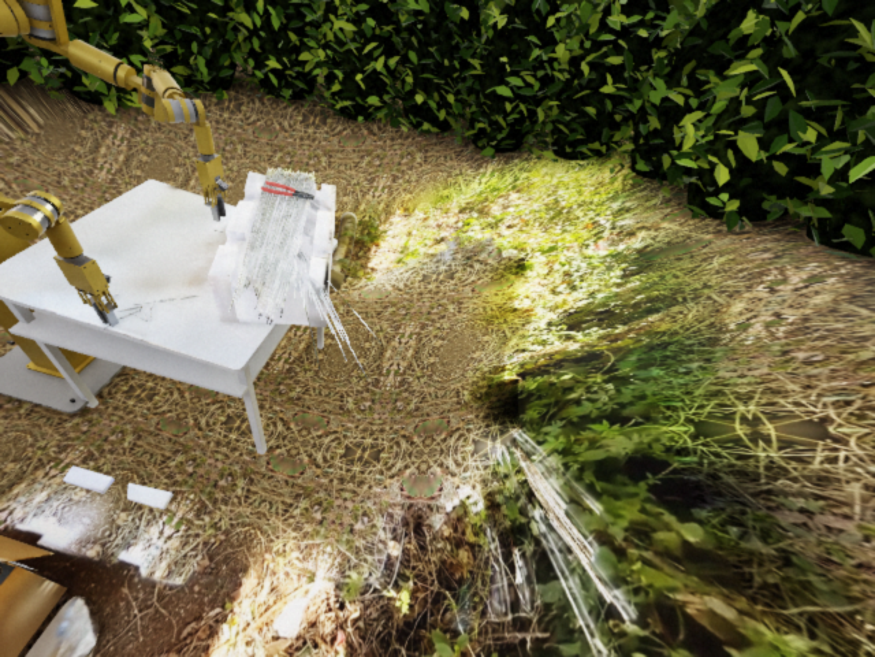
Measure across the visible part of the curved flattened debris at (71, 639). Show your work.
Physical size: about 15.0 cm
Opposite edges: (50, 623), (88, 652)
Apparent size = sqrt((88 - 50)^2 + (652 - 623)^2) = 48 px
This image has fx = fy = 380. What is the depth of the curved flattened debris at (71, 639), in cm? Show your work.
Distance from the camera = focal length * physical size / apparent size = 380 * 15.0 / 48 = 118.8 cm
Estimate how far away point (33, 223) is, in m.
0.807
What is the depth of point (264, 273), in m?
1.156
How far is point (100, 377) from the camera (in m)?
1.678
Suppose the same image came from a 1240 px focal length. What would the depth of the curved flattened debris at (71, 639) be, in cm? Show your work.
Distance from the camera = focal length * physical size / apparent size = 1240 * 15.0 / 48 = 387.5 cm
